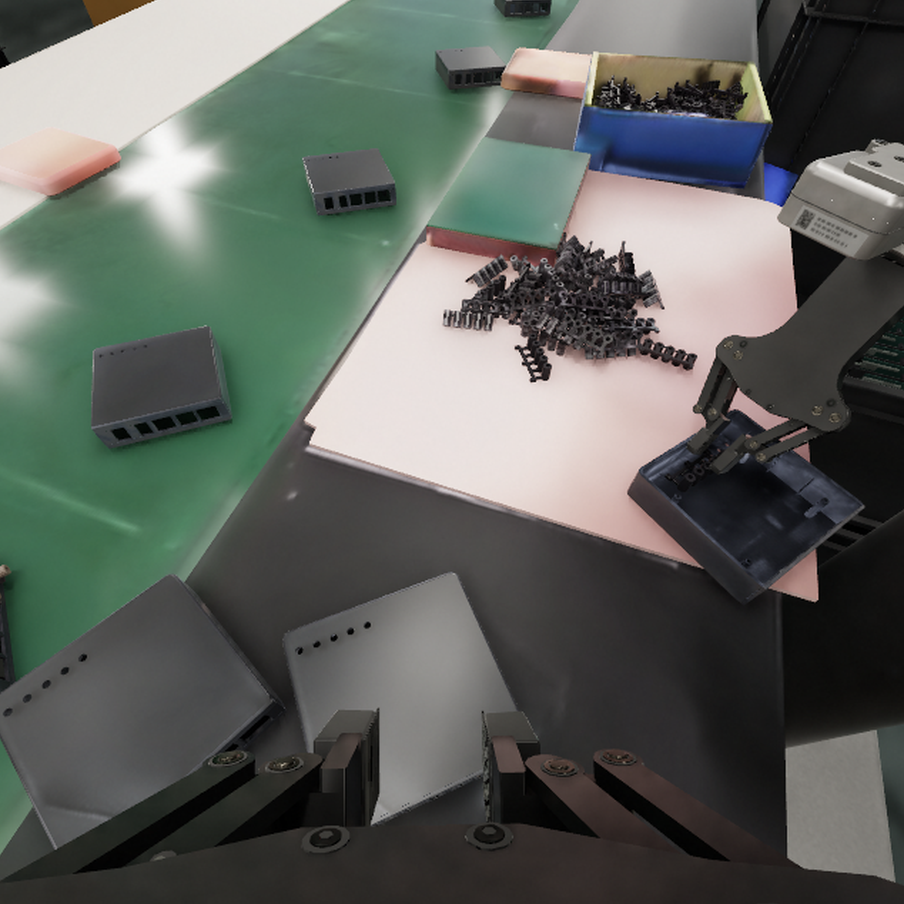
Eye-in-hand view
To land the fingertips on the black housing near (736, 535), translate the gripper 210 millimeters to the right, 50 millimeters up and 247 millimeters forward.
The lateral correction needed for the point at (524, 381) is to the right.
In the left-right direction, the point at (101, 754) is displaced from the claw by 174 millimeters to the left.
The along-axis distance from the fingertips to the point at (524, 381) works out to 320 millimeters.
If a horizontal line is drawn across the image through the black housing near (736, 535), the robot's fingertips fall below it.
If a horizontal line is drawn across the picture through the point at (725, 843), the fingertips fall above it.
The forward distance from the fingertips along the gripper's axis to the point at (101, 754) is 155 millimeters.
